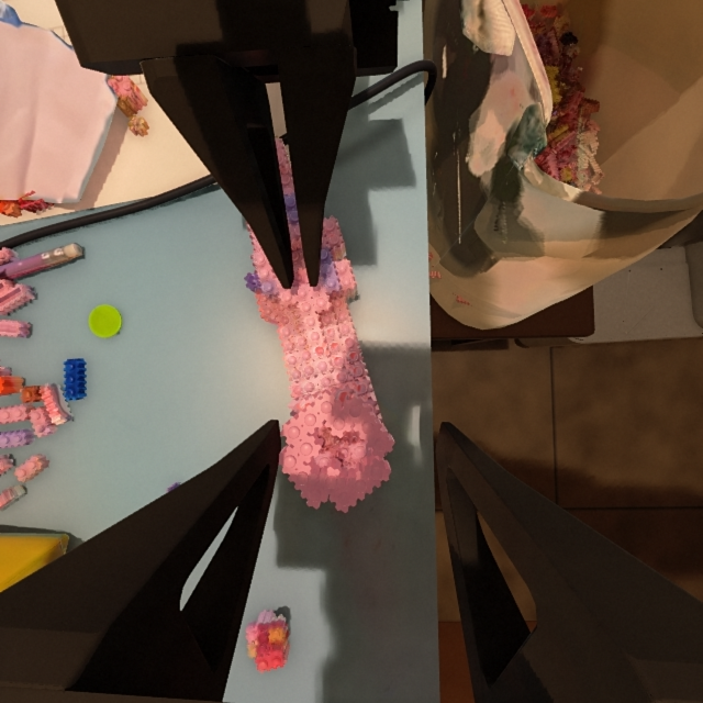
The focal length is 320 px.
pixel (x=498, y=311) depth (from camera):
33.4 centimetres
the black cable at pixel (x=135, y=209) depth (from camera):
19.0 centimetres
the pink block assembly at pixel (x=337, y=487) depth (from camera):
11.5 centimetres
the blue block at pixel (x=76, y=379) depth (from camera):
18.5 centimetres
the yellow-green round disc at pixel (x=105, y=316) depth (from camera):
19.0 centimetres
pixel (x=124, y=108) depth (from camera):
18.7 centimetres
